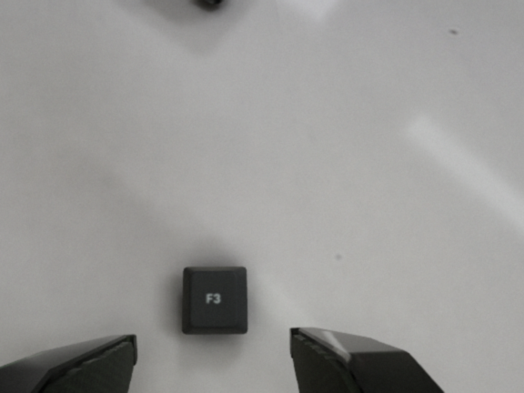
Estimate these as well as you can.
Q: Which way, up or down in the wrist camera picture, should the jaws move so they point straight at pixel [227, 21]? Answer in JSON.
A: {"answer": "up"}
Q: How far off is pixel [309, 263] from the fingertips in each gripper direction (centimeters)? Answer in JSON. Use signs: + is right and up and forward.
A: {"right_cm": 2.7, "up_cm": 0.4, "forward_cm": 3.9}
